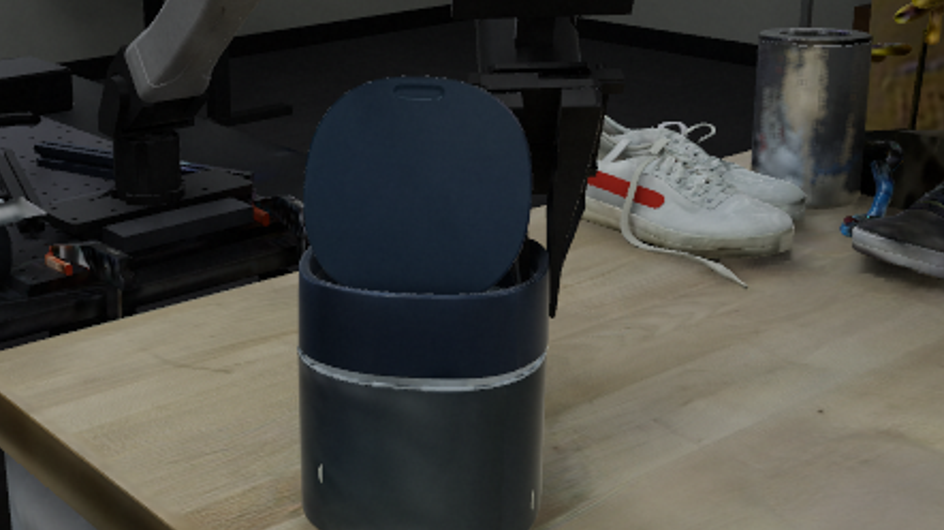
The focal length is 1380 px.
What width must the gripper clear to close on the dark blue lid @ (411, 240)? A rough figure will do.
About 11 cm across.
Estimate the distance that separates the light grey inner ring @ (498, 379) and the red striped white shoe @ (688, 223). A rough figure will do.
About 52 cm.
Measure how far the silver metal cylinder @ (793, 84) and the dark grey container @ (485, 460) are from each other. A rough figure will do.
Approximately 69 cm.
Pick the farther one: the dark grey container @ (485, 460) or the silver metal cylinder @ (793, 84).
The silver metal cylinder is further.
